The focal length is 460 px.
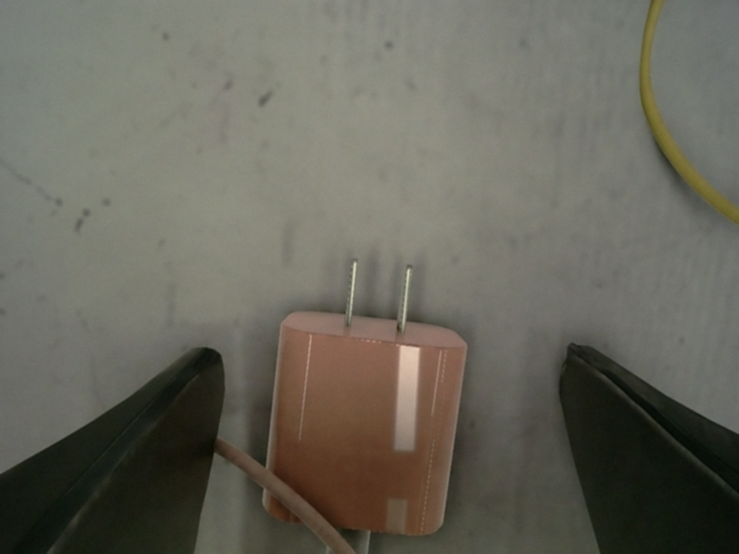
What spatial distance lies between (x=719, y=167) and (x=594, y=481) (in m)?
0.089

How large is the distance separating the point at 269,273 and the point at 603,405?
0.084m

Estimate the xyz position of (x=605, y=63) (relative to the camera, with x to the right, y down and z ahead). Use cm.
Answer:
(6.1, -5.5, 11.9)

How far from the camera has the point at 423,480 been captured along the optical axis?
100mm

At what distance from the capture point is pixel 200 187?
0.121 m

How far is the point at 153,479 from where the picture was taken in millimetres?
75

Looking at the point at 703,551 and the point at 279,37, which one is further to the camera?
the point at 279,37

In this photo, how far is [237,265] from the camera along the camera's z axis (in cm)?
12.3

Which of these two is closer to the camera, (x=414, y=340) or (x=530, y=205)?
(x=414, y=340)

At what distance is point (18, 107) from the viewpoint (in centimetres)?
11.9

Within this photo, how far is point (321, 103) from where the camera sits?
119 mm

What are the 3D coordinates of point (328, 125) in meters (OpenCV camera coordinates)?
(-0.011, -0.039, 0.120)

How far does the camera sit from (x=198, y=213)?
0.121 metres

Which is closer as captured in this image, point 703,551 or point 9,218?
point 703,551

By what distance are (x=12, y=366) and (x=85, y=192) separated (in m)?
0.051

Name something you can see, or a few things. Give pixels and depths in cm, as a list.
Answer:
- orange plug (385, 437): 9.9 cm
- yellow cable (659, 123): 11.8 cm
- pink cable (250, 468): 9.6 cm

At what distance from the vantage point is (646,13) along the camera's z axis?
118mm

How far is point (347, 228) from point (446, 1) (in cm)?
6.3
